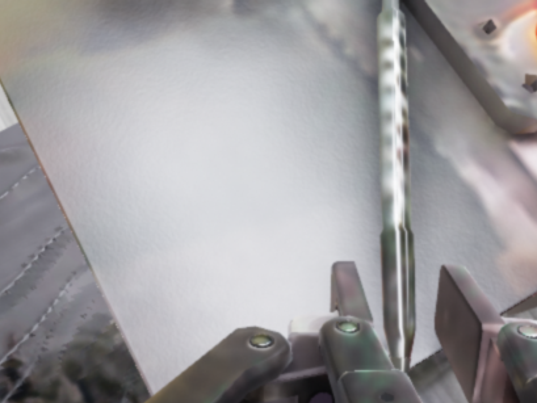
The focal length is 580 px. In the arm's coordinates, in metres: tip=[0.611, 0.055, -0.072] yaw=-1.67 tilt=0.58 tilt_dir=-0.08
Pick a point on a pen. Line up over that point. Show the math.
Pen: at (391, 255)
Where the gripper would land: (386, 299)
Offset right in the picture: about 0.002 m
Offset up in the picture: about 0.014 m
Picture right, in the arm's axes = (cos(yaw), sin(yaw)) = (cos(-1.67), sin(-1.67)) = (-0.099, -0.995)
Picture up, in the arm's axes = (-sin(yaw), cos(yaw)) = (0.995, -0.099)
Move = offset right * picture right + offset up * picture up = 0.002 * (-0.099, -0.995) + 0.014 * (0.995, -0.099) = (0.014, -0.003) m
Goal = tip + move = (0.611, 0.055) + (0.014, -0.003) = (0.625, 0.052) m
Length of the move = sqrt(0.014^2 + (-0.003)^2) = 0.014 m
Lined up already (within 0.02 m)? 0.014 < 0.02, so yes
